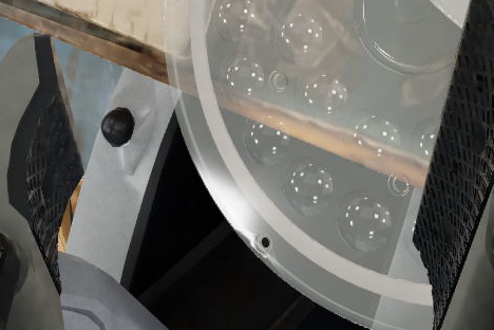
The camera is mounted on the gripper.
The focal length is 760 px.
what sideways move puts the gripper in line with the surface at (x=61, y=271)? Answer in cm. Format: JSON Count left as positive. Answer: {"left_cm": 11.1}
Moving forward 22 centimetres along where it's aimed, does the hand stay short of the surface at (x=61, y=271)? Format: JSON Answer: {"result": false}
